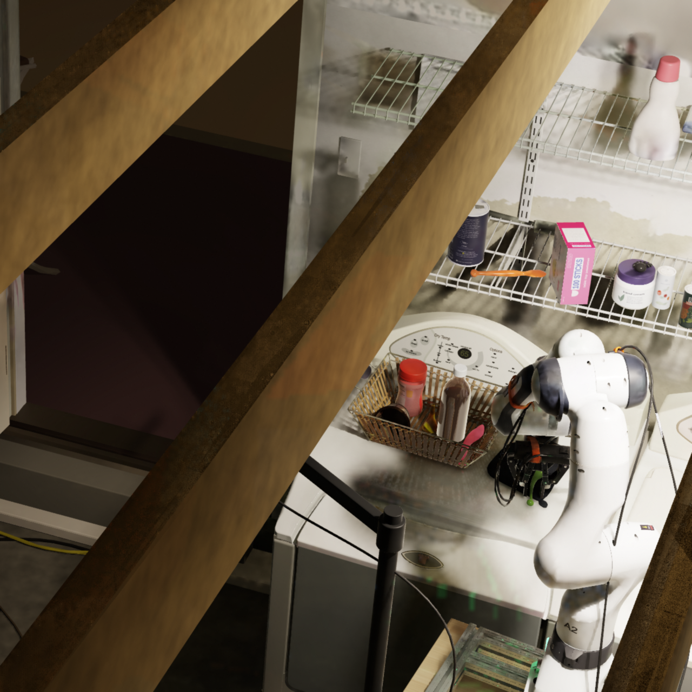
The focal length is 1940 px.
**Question:** how far is it the pink box @ x=571, y=253 to the basket @ x=487, y=438
**Answer:** Around 0.46 m

**Question:** How far off is the pink box @ x=571, y=253 from whoever took this picture?
**Answer:** Around 4.29 m

**Question:** What distance is point x=592, y=244 from the camera at?
**Answer:** Around 4.30 m

**Question:** what depth is the white jar @ x=639, y=292 at
**Answer:** Around 4.34 m

